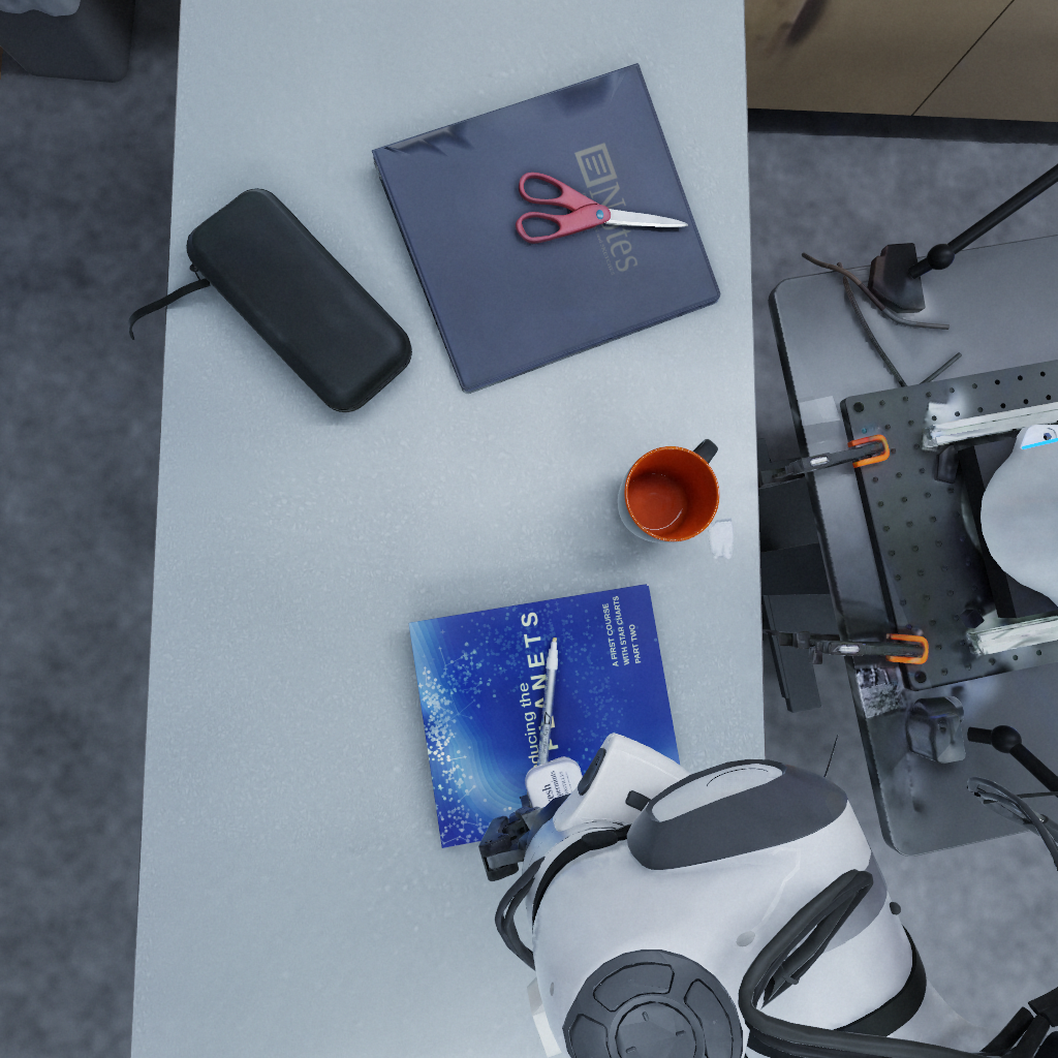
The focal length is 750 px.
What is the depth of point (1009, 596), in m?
0.719
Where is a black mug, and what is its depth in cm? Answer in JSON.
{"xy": [667, 487], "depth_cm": 76.4}
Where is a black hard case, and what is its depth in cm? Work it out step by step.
Pixel: (262, 237)
Edges: (214, 213), (381, 389)
Apparent size = √((381 − 214)² + (389 − 213)²) = 243 px
Actual size ≈ 22.9 cm
Depth = focal length × actual size / apparent size = 750 × 22.9 / 243 = 70.7 cm
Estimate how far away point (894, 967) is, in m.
0.342
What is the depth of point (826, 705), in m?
1.522
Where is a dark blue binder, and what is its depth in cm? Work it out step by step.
Pixel: (608, 121)
Edges: (416, 273), (679, 179)
Apparent size = √((679 − 416)² + (273 − 179)²) = 279 px
Actual size ≈ 29.2 cm
Depth = focal length × actual size / apparent size = 750 × 29.2 / 279 = 78.5 cm
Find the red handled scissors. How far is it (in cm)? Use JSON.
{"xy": [586, 219], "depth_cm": 76.6}
